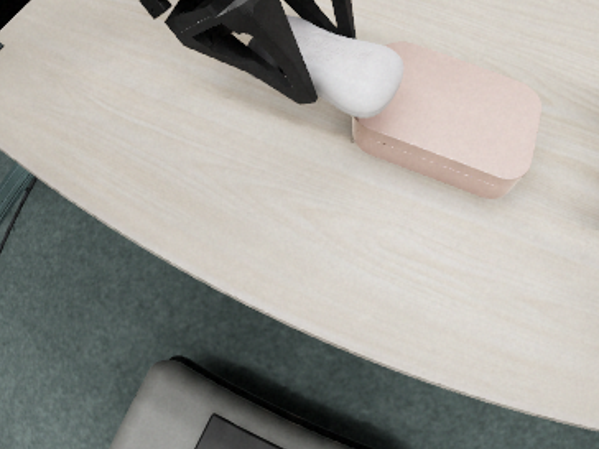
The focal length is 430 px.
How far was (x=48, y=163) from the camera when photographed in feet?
1.02

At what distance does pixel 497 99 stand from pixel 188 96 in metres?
0.23

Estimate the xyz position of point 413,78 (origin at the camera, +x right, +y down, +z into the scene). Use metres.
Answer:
(0.077, -0.099, 0.273)

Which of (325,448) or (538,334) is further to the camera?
(325,448)

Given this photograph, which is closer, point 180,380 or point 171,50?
point 171,50

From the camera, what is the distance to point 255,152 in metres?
0.30

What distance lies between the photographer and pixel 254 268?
10.49 inches

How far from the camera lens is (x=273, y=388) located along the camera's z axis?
2.684 ft

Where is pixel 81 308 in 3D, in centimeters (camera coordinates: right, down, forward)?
(-50.7, 20.7, 91.0)

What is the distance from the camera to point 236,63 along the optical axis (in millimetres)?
216

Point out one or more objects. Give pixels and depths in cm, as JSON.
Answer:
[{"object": "pink rounded box", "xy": [479, 125], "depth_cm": 25.4}]

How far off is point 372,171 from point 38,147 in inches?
10.92

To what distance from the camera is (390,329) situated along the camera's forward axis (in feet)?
0.80

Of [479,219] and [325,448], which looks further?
[325,448]

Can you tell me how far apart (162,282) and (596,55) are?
891 mm

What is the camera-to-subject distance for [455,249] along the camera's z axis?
0.26 m

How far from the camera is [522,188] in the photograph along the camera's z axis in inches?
10.66

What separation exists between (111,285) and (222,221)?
2.515 ft
